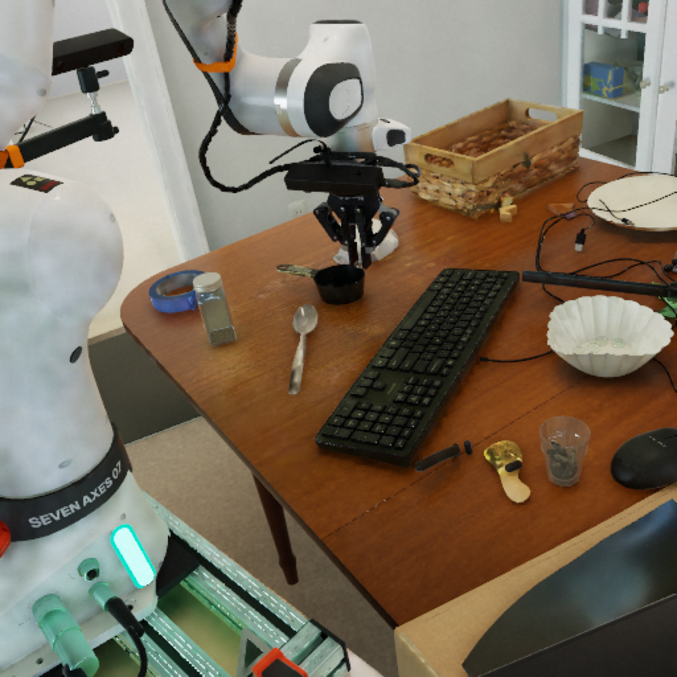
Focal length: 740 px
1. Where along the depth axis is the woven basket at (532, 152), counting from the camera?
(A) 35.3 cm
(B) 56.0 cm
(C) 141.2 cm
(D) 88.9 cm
C
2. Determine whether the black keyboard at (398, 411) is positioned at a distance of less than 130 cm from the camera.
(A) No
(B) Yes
B
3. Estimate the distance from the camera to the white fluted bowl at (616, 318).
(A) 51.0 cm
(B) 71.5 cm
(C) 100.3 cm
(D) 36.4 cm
C
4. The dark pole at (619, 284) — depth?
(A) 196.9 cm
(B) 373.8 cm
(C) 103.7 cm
C
